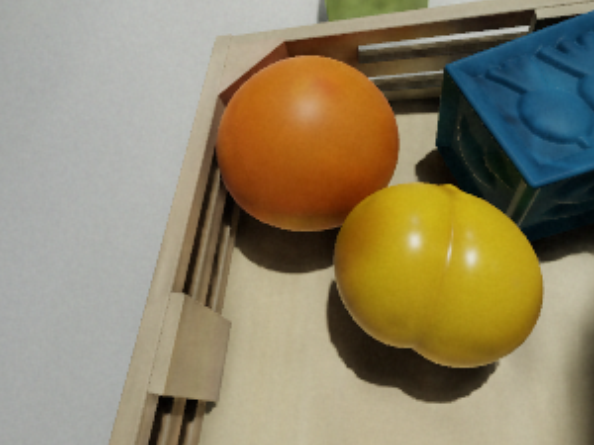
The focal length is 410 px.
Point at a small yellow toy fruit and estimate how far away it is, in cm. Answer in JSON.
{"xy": [418, 279], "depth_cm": 11.3}
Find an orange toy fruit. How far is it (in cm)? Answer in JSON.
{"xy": [323, 123], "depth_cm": 13.9}
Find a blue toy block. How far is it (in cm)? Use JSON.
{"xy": [521, 149], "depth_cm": 12.6}
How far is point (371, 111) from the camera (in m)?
0.145
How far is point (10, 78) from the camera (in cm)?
34.2
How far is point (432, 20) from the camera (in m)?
0.166
